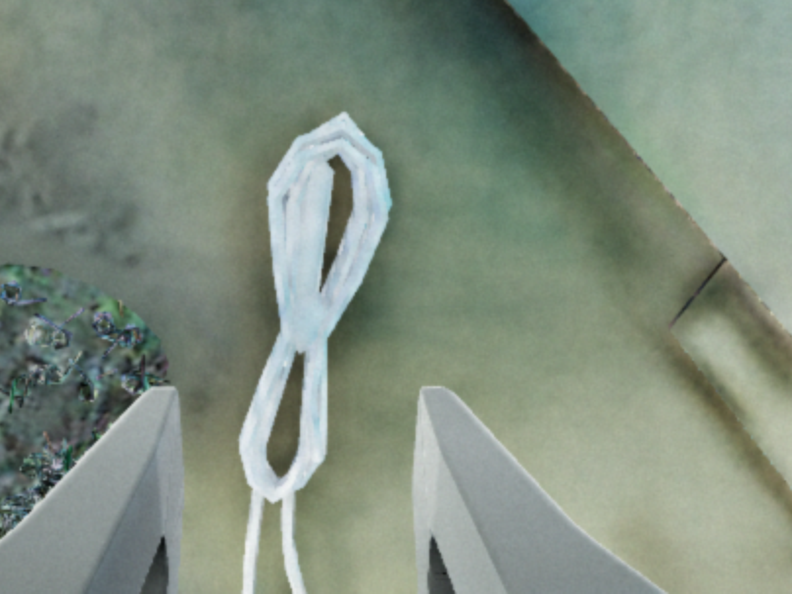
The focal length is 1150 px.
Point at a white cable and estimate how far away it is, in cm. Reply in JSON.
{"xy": [297, 259], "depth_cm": 14.9}
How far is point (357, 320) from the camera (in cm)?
15.6
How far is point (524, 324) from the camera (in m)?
0.16
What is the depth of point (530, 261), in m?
0.15
